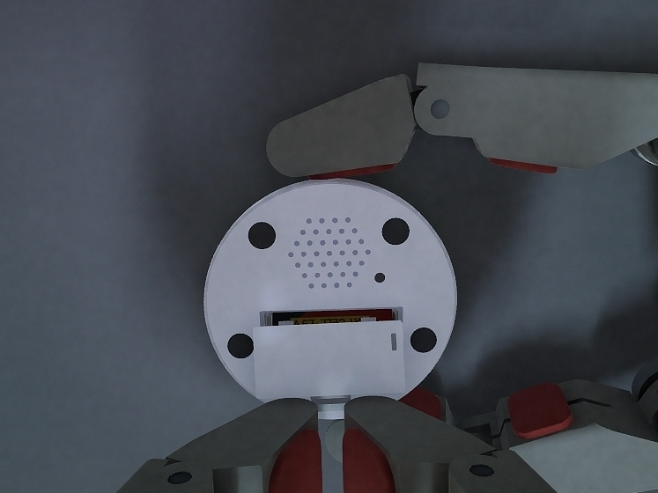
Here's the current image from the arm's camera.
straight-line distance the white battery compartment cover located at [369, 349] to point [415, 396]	5.1 cm.
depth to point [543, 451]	19.4 cm.
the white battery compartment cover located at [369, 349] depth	18.8 cm.
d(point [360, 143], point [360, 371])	7.6 cm.
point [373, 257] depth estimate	19.2 cm.
